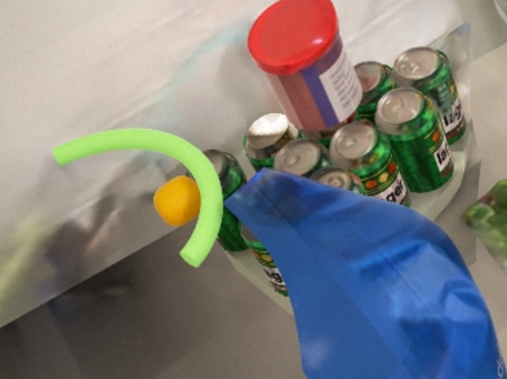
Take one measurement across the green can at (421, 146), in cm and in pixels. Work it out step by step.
True size ≈ 12.2 cm
Edges: (393, 90), (441, 186)
Size in pixels = √((441 − 393)² + (186 − 90)²) = 107 px
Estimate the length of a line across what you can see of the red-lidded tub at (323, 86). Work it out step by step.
True size ≈ 8.8 cm
Edges: (281, 107), (354, 72)
Size in pixels = √((354 − 281)² + (107 − 72)²) = 81 px
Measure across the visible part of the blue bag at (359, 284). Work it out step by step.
True size ≈ 15.4 cm
Edges: (294, 316), (452, 241)
Size in pixels = √((452 − 294)² + (316 − 241)²) = 175 px
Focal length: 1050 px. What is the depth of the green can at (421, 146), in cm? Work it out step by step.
Depth = focal length × true size / size in pixels = 1050 × 12.2 / 107 = 119.7 cm
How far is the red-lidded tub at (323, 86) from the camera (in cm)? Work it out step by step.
Depth = focal length × true size / size in pixels = 1050 × 8.8 / 81 = 114.1 cm
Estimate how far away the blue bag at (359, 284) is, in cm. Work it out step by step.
Depth = focal length × true size / size in pixels = 1050 × 15.4 / 175 = 92.4 cm
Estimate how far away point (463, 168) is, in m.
1.218
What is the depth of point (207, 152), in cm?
118.4
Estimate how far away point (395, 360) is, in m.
0.823
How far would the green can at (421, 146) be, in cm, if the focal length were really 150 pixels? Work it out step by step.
Depth = focal length × true size / size in pixels = 150 × 12.2 / 107 = 17.1 cm
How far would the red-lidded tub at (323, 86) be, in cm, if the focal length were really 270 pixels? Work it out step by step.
Depth = focal length × true size / size in pixels = 270 × 8.8 / 81 = 29.3 cm
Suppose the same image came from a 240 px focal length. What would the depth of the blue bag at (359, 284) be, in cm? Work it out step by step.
Depth = focal length × true size / size in pixels = 240 × 15.4 / 175 = 21.1 cm
